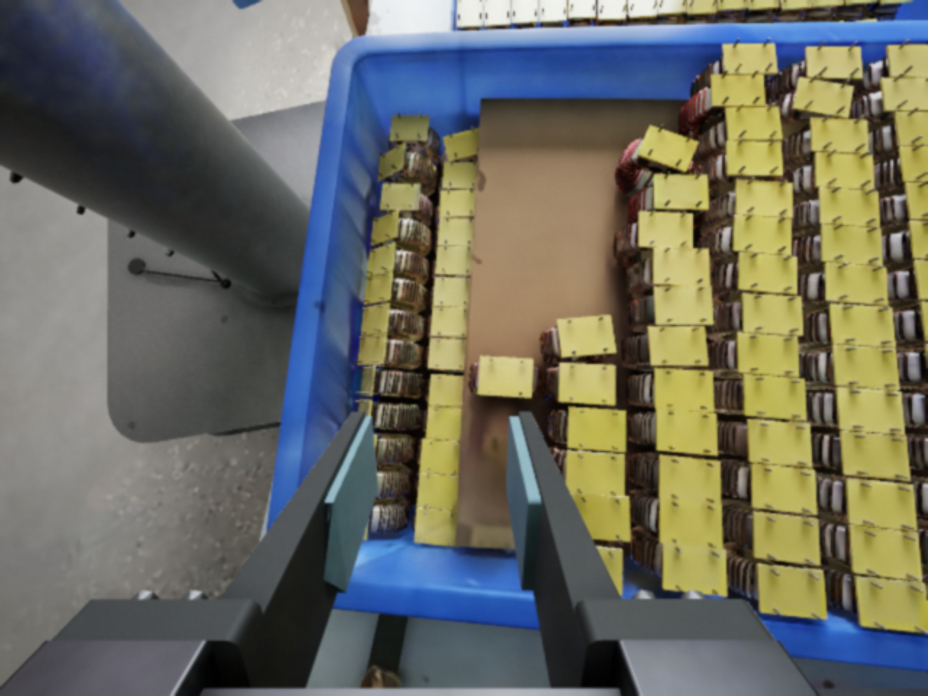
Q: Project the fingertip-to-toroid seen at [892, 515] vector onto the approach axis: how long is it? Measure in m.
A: Still 0.013 meters.
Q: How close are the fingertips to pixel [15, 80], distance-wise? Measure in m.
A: About 0.342 meters.
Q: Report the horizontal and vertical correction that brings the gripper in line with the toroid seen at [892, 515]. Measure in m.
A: 0.179 meters to the right and 0.039 meters down to line up with the toroid seen at [892, 515].
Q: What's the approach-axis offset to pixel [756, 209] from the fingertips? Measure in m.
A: 0.080 meters forward.
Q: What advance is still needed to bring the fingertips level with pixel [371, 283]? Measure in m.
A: 0.127 meters forward.
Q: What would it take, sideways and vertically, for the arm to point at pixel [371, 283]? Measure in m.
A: 0.050 meters to the left and 0.034 meters up in the tool frame.
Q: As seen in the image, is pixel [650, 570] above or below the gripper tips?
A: Pixel [650, 570] appears below the gripper tips in the image.
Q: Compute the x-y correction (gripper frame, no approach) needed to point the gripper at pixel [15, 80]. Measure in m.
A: The sideways and vertical offset from the gripper's axis to pixel [15, 80] is 0.262 meters to the left and 0.150 meters up.
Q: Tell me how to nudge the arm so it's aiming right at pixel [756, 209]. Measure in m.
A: About 0.143 meters to the right and 0.077 meters up.
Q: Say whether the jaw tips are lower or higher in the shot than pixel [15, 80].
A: The jaw tips are lower in the shot.
